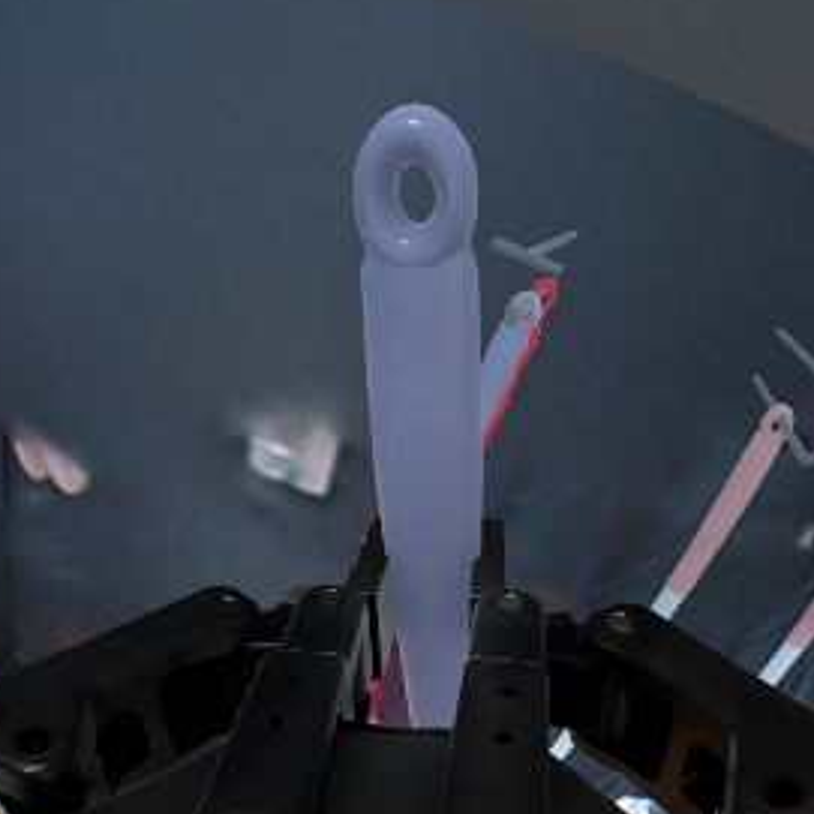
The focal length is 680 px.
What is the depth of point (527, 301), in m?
0.408
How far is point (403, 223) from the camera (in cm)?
11.0
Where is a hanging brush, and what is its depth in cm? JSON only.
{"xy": [731, 500], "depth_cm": 42.7}
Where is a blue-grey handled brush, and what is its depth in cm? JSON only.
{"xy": [440, 274], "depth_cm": 10.9}
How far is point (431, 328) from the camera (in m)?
0.112
